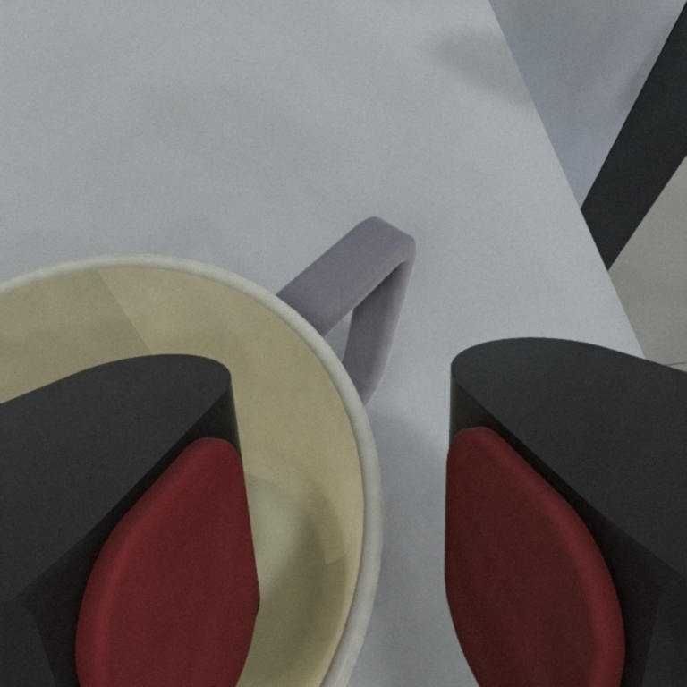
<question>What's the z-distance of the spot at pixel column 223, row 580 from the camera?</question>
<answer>65 mm.</answer>
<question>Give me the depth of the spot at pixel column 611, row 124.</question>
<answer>510 mm.</answer>
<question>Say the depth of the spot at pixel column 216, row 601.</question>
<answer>63 mm.</answer>
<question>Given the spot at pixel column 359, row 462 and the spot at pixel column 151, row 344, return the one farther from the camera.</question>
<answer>The spot at pixel column 151, row 344.</answer>
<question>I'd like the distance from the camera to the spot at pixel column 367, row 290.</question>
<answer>113 mm.</answer>
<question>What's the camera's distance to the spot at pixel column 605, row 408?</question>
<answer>60 mm.</answer>
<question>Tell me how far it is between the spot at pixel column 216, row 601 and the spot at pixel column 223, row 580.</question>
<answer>2 mm.</answer>
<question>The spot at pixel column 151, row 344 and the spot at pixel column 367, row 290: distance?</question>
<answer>50 mm.</answer>
